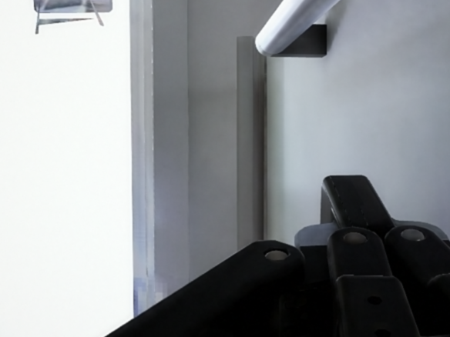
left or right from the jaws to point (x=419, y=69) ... Right
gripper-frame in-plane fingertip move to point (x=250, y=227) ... 0.3in left, 6.4in down
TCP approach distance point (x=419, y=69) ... 1.1in
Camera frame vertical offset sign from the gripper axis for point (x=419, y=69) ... Up
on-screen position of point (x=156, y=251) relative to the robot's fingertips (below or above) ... Below
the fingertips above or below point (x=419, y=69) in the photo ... Below
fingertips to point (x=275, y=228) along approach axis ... 10.6in
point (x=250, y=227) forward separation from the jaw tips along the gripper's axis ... 12.0in
